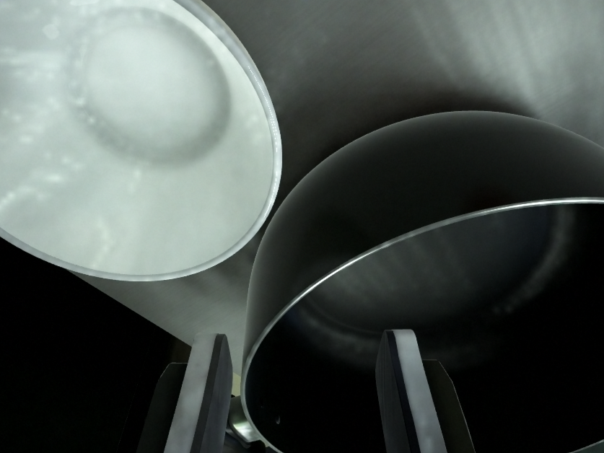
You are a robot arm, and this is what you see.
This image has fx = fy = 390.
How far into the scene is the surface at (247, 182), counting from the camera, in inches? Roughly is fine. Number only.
7
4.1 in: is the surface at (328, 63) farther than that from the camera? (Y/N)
Y.
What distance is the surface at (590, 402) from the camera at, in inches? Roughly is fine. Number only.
10
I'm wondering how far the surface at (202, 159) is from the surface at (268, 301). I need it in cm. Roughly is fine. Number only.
9
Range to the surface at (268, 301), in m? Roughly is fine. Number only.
0.17
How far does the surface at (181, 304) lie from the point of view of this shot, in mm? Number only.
310
